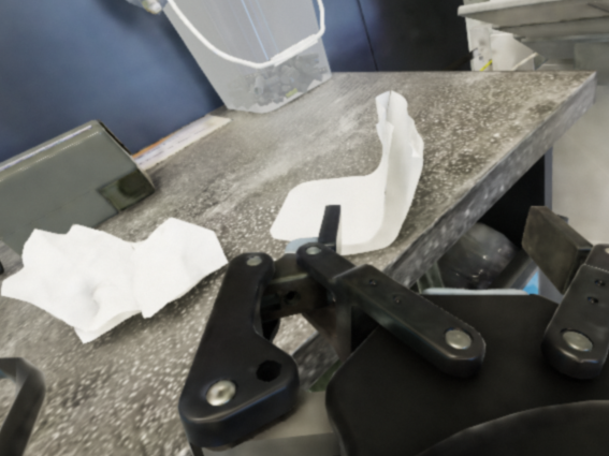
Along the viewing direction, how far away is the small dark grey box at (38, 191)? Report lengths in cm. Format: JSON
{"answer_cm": 44}
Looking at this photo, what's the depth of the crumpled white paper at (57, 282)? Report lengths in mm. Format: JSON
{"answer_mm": 272}
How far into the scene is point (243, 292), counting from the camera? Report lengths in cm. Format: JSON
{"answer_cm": 10}
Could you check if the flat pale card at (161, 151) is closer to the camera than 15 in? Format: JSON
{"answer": false}
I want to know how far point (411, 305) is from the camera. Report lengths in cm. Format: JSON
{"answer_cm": 8}
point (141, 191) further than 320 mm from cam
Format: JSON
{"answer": true}
